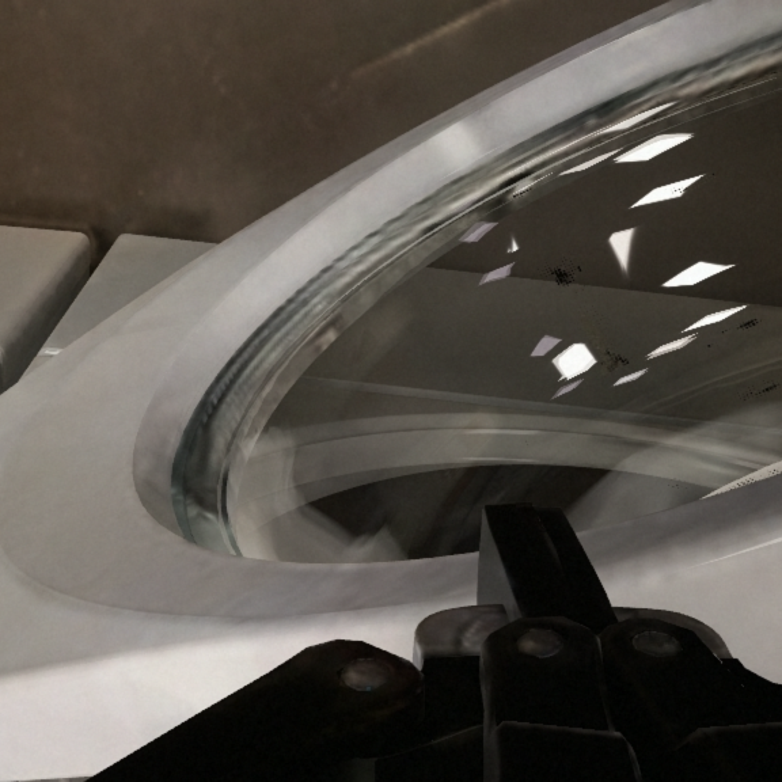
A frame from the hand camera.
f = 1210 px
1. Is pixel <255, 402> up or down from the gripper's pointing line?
down
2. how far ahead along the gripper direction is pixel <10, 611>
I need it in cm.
approx. 14.2 cm
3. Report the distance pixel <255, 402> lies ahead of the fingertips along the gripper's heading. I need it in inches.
approx. 12.8 in
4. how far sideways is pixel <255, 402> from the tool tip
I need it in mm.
left: 47 mm
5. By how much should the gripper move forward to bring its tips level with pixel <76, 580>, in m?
approx. 0.142 m
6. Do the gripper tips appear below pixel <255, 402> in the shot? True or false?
true
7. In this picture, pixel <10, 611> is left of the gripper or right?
left
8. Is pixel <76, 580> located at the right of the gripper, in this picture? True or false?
false
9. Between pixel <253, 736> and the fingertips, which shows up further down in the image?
pixel <253, 736>
